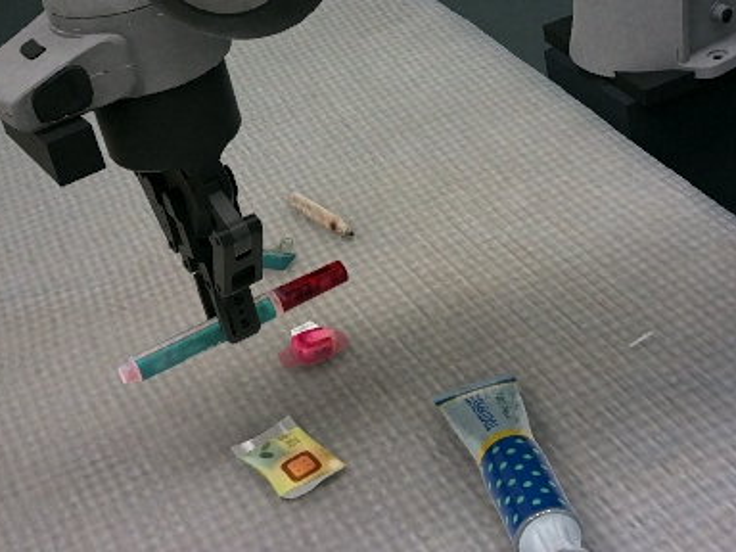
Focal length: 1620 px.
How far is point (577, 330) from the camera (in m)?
1.025
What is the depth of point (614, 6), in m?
1.273
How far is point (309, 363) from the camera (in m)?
1.042
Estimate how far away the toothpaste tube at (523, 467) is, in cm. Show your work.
True size ≈ 3.6 cm
Opposite edges: (484, 485), (546, 457)
Size in pixels = √((546 − 484)² + (485 − 457)²) = 68 px
Depth = focal length × true size ÷ size in pixels = 1620 × 3.6 ÷ 68 = 85.8 cm
